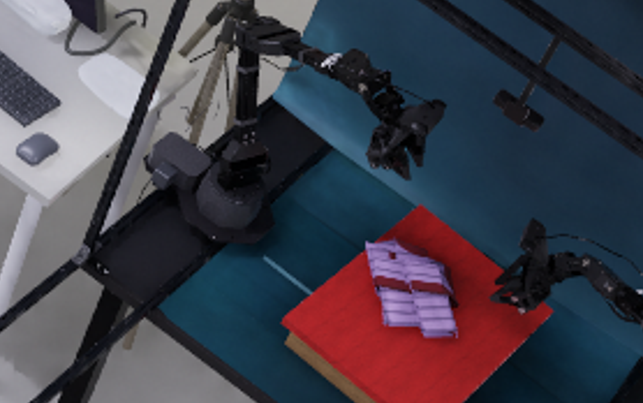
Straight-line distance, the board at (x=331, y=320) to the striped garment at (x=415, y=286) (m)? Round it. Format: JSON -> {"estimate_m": 0.2}
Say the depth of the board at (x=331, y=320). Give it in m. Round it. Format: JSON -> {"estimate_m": 3.8}
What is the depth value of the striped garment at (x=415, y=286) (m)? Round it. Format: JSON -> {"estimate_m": 3.9}
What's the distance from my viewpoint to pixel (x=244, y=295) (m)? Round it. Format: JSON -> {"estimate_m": 3.9}
